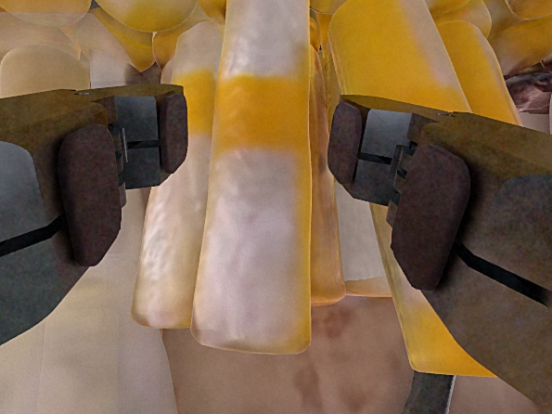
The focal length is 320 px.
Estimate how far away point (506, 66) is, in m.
0.359
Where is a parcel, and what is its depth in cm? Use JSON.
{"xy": [254, 217], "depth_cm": 15.9}
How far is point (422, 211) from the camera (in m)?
0.068
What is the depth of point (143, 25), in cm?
28.5
